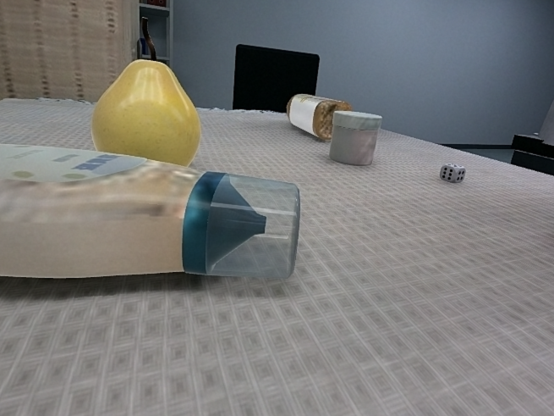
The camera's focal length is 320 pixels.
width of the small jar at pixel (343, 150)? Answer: 4.8 centimetres
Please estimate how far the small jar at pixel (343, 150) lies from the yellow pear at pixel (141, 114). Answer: 20.8 centimetres
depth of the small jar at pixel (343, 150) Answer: 33.8 centimetres
